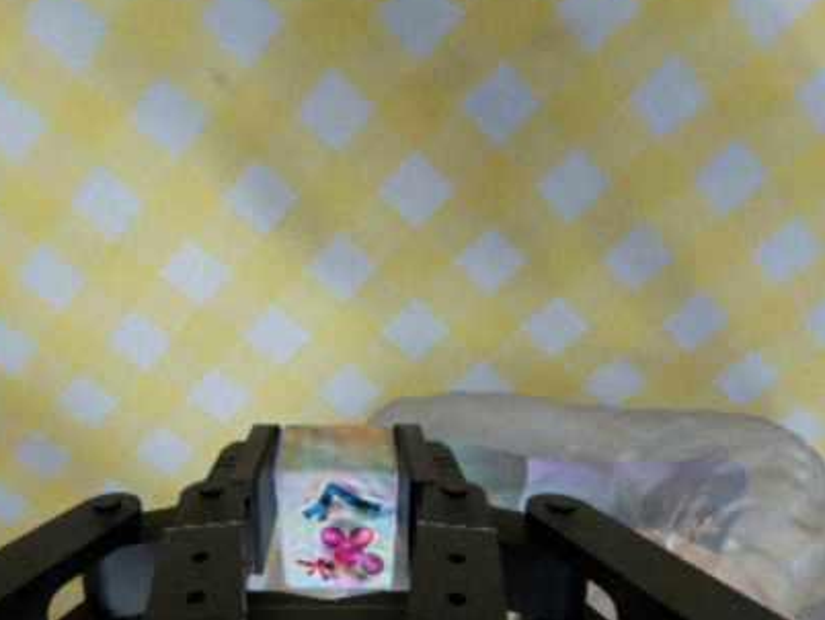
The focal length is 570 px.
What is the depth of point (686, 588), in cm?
8.2
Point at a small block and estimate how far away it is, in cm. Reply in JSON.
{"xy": [341, 479], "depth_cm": 14.0}
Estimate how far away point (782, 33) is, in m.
0.253
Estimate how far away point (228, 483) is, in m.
0.115
